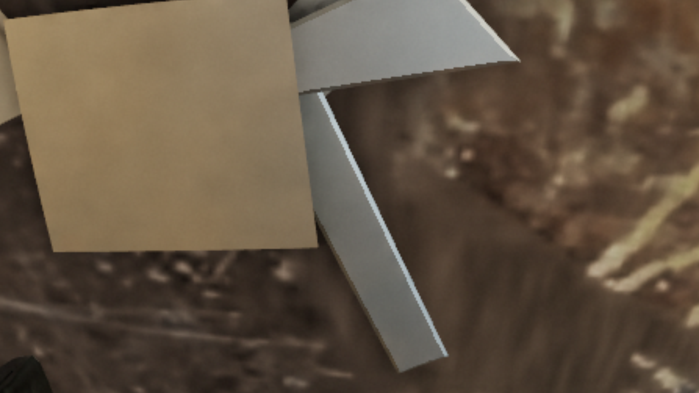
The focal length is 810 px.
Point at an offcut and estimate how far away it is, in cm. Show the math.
Position in the image: (372, 21)
Opposite edges: (291, 39), (476, 11)
Size in pixels = sqrt((476 - 291)**2 + (39 - 11)**2) = 187 px
Real size ~ 4.5 cm
Depth = focal length * real size / size in pixels = 810 * 4.5 / 187 = 19.5 cm
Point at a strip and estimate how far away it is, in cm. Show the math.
Position in the image: (335, 196)
Opposite edges: (330, 246), (384, 220)
Size in pixels = sqrt((384 - 330)**2 + (246 - 220)**2) = 60 px
Real size ~ 1.7 cm
Depth = focal length * real size / size in pixels = 810 * 1.7 / 60 = 22.9 cm
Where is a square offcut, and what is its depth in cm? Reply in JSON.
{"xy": [207, 72], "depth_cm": 19.5}
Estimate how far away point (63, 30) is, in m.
0.19
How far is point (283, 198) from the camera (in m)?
0.21
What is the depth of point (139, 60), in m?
0.19
